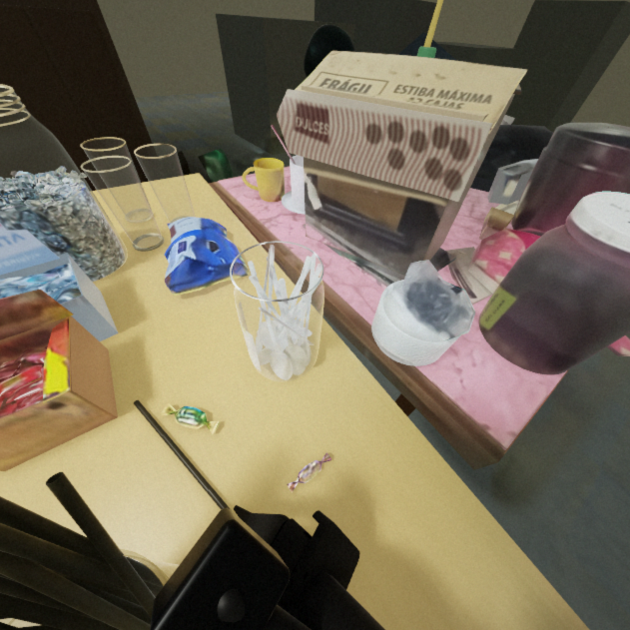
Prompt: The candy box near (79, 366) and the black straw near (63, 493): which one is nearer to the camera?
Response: black straw

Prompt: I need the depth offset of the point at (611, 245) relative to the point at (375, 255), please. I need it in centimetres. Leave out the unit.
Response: -20.0

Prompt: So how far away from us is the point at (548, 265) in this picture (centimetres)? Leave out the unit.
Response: 27.8

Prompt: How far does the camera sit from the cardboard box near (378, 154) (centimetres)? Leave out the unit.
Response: 30.5

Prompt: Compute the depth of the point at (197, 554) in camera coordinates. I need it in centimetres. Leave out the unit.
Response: 11.0

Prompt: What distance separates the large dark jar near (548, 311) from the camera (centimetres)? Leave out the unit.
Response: 28.6

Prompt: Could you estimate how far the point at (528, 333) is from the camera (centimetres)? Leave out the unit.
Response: 31.5

